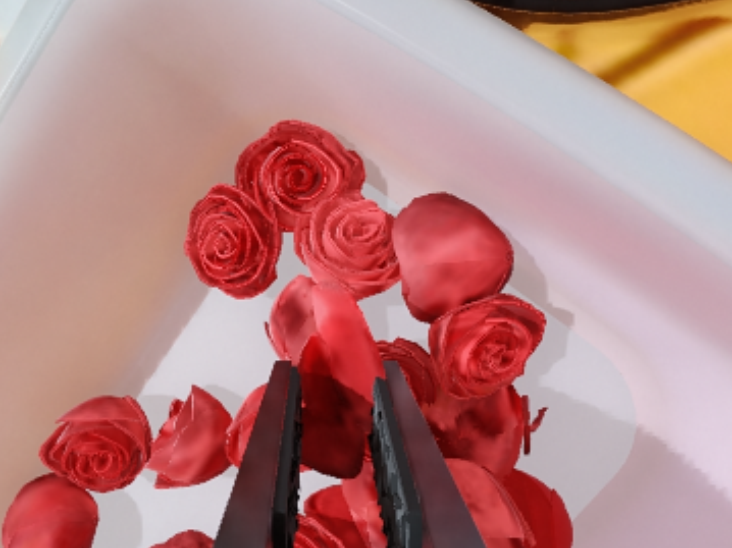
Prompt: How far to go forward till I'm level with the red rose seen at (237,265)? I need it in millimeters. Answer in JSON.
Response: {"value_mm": 36}

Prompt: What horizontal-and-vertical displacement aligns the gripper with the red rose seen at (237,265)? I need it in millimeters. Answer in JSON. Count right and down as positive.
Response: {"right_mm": -29, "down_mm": -27}

